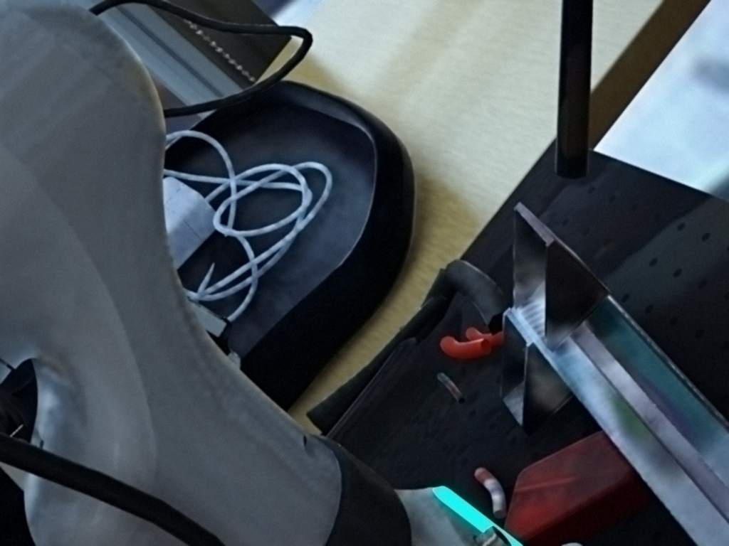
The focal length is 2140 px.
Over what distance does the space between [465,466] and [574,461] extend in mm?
115

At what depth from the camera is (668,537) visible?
1.037 m

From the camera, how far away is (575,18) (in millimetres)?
1103

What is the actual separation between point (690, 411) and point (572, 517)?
97 millimetres

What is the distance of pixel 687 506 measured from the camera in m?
0.968

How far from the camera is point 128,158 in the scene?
0.812 meters

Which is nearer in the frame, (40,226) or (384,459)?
(40,226)

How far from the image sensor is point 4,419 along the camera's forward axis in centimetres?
138.9

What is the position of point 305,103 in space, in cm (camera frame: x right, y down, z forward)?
(-4.2, -12.1, 152.6)

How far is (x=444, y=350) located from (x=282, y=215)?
0.272m

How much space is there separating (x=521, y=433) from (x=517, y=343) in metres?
0.050

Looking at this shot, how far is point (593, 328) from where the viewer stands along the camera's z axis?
1.108 meters

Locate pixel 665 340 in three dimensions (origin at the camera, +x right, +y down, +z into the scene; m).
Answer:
(0.160, 0.036, 1.136)

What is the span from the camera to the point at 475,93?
4.861 ft

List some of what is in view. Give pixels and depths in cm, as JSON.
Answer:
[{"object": "white charging cable", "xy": [229, 231], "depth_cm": 145.4}]

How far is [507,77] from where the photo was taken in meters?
1.463

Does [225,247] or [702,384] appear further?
[225,247]

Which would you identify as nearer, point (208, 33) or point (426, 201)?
point (426, 201)
